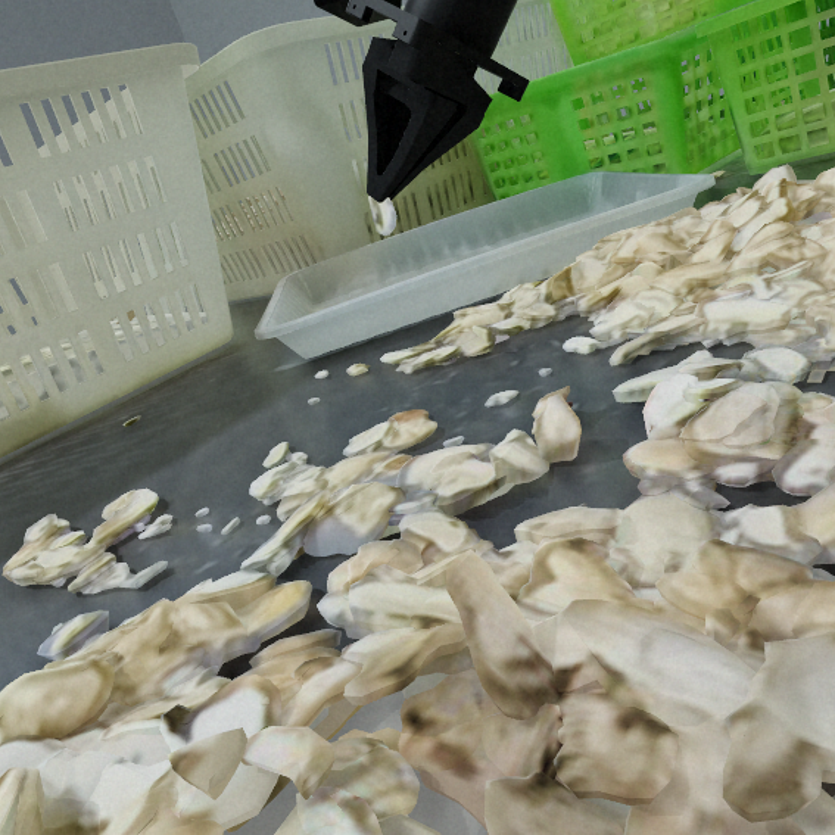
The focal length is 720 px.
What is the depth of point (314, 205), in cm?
55.3
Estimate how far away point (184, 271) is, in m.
0.474
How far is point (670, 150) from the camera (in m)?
0.514
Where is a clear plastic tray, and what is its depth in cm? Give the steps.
Location: (311, 318)
Endpoints: (254, 329), (709, 175)
Apparent span = √((709 − 254)² + (329 − 175)²) = 480 px
Actual span ≈ 26.9 cm
Depth = focal length × actual span ÷ apparent span = 720 × 26.9 ÷ 480 = 40.4 cm
